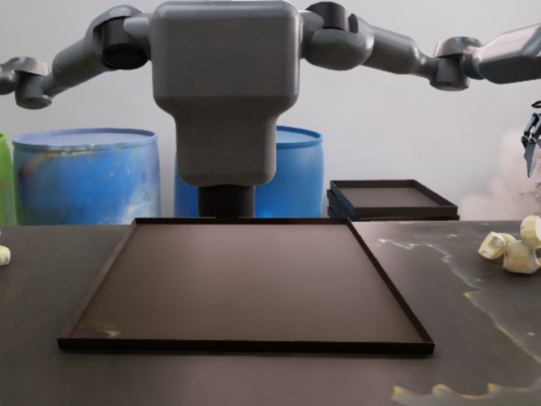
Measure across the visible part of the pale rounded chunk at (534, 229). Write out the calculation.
True size: about 4.3 cm
Opposite edges: (534, 216), (534, 248)
Apparent size = 248 - 216 = 32 px
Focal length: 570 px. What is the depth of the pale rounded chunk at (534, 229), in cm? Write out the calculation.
Depth = focal length * true size / apparent size = 570 * 4.3 / 32 = 76.6 cm
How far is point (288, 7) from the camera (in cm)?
112.9
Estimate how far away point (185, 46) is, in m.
1.130
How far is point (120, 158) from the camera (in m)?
2.089
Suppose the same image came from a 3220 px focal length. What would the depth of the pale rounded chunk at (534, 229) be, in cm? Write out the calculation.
Depth = focal length * true size / apparent size = 3220 * 4.3 / 32 = 432.7 cm
